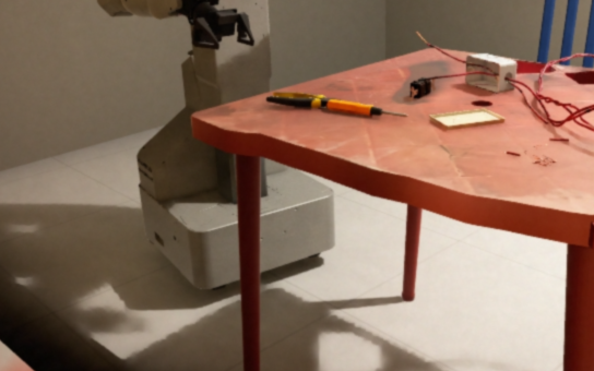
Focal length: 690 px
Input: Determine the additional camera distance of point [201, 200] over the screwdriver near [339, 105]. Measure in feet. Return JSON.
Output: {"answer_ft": 2.9}
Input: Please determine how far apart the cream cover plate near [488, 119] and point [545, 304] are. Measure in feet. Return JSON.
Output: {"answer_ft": 3.2}
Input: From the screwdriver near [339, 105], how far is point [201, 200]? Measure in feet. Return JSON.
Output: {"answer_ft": 3.2}
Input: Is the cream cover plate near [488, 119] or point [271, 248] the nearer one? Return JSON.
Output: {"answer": "cream cover plate near [488, 119]"}
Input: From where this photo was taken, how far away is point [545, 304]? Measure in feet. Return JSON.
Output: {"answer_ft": 6.5}
